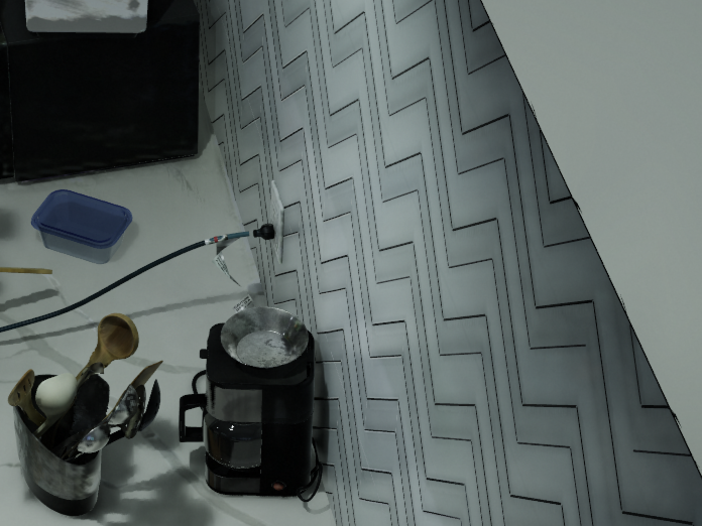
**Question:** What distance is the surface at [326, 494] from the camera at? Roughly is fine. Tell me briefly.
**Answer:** Around 13 ft.

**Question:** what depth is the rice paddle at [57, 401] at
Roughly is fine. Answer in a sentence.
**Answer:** That's 13 ft.

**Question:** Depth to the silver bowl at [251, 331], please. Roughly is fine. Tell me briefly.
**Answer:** Depth: 13 ft.

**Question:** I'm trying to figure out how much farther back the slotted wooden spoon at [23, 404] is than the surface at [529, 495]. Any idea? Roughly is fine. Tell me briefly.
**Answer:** Estimated 3 ft.

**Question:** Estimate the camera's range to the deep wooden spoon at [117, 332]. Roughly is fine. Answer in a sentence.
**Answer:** I'd say 12 ft.

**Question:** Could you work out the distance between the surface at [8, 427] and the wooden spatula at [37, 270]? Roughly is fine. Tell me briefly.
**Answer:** approx 1 ft

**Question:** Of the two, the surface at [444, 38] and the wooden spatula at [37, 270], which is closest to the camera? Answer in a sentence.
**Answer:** The surface at [444, 38] is closest.

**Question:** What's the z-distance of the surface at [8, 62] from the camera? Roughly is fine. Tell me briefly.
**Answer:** About 14 ft.

